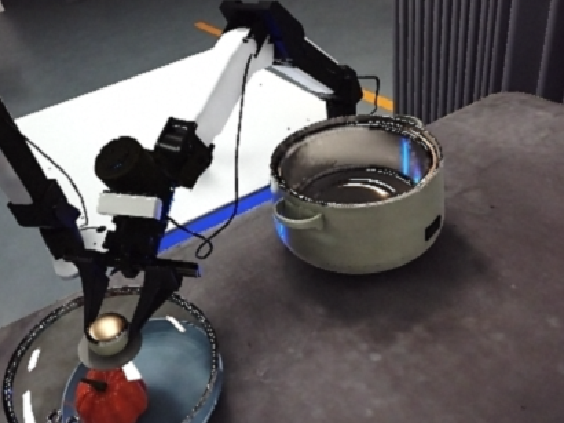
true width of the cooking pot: 22.8 centimetres
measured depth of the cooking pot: 77.0 centimetres
